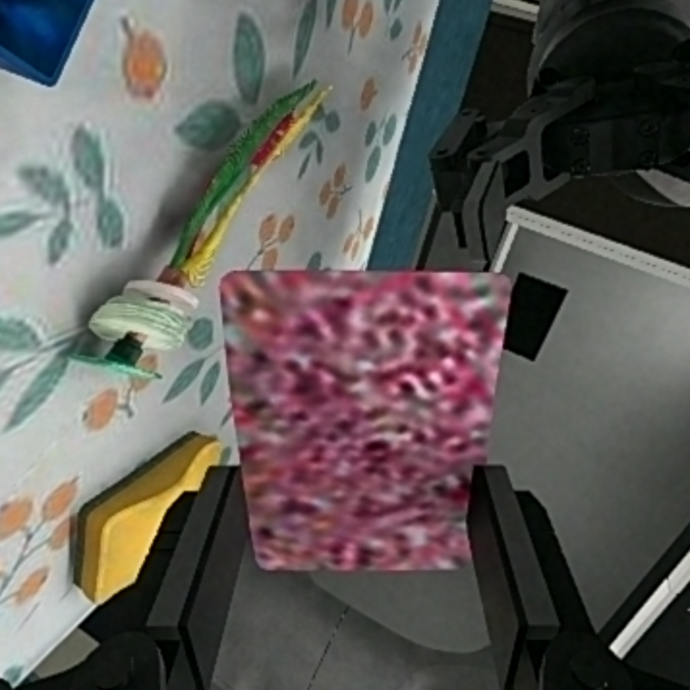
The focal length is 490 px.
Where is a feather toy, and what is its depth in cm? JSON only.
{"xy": [163, 323], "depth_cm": 21.5}
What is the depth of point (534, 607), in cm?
8.1
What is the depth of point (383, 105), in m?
0.436
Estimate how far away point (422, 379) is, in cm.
10.1
